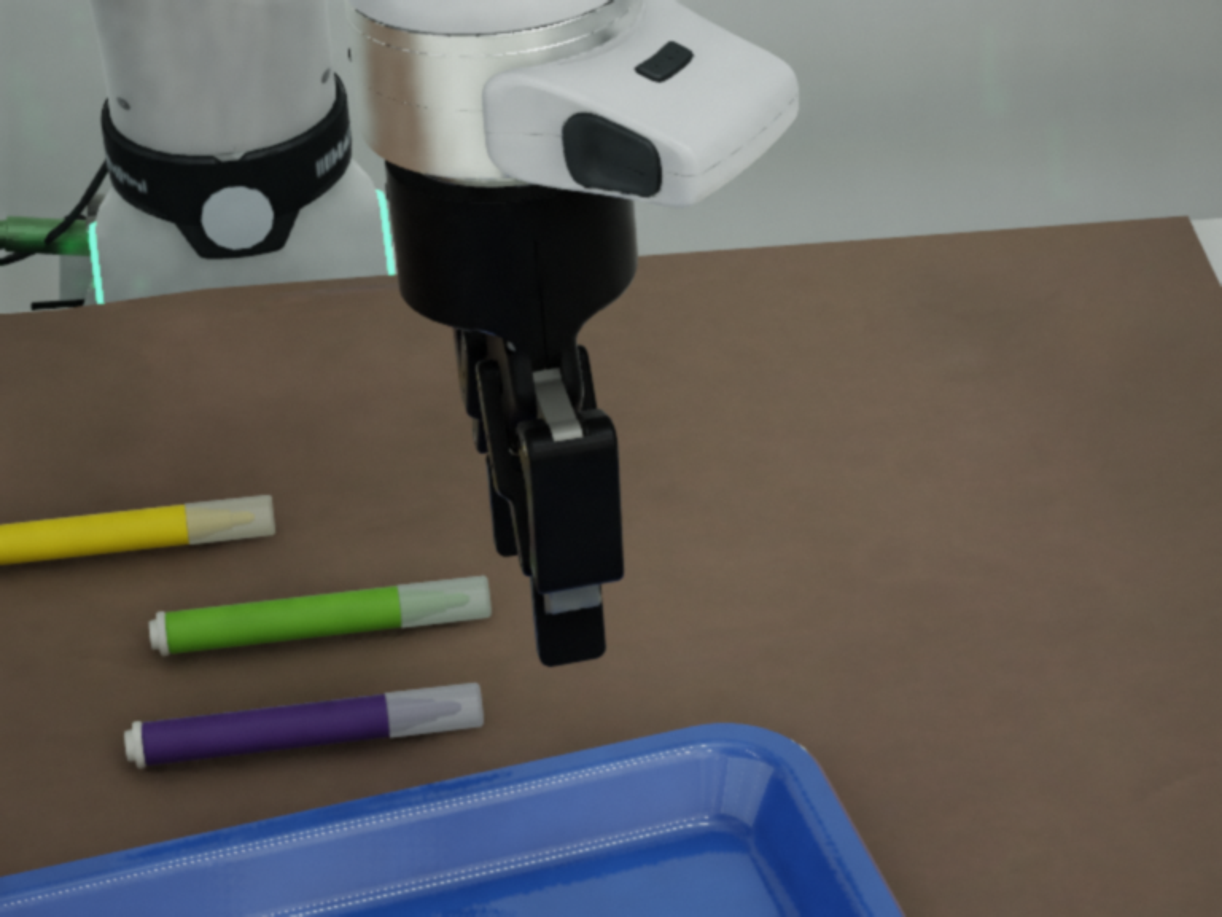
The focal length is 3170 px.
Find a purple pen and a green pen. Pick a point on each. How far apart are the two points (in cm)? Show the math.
Purple pen: pixel (221, 726), depth ~ 114.0 cm
Green pen: pixel (202, 637), depth ~ 119.4 cm
Difference in the image plane ~ 3.2 cm
Depth difference = 119.4 - 114.0 = 5.4 cm
Distance = sqrt(difference in the image plane**2 + depth difference**2) = sqrt(3.2**2 + 5.4**2) = 6.3 cm
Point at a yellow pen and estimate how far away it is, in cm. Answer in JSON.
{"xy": [24, 548], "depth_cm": 124.7}
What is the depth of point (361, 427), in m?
1.33
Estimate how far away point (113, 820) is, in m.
1.12
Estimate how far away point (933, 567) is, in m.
1.23
